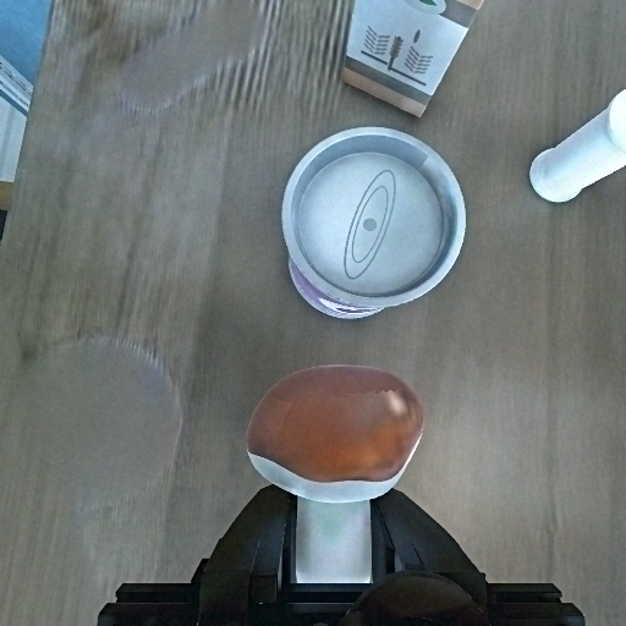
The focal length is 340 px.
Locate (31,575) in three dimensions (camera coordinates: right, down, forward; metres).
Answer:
(-0.134, 0.124, 0.161)

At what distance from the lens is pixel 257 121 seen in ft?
0.598

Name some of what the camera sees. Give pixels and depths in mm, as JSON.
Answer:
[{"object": "round can", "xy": [349, 209], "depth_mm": 123}, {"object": "white spool", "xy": [585, 158], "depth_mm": 154}, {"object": "mushroom", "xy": [322, 450], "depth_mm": 83}]

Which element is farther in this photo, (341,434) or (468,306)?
(468,306)

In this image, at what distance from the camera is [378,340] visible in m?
0.176

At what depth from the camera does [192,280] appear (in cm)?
17.4

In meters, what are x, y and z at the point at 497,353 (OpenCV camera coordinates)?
(0.096, 0.021, 0.177)

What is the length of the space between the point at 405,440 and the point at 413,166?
0.095 m

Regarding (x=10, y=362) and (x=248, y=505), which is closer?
(x=248, y=505)

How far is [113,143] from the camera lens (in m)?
0.178

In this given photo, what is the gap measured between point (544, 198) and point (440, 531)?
179 mm

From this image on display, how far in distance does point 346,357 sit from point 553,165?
0.464 feet

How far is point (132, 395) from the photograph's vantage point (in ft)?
0.555

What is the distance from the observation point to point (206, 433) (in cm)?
16.9

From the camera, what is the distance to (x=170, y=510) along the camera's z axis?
16.6 cm

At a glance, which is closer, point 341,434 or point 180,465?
point 341,434

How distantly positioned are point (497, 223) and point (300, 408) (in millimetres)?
158

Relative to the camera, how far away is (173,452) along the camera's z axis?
168 mm
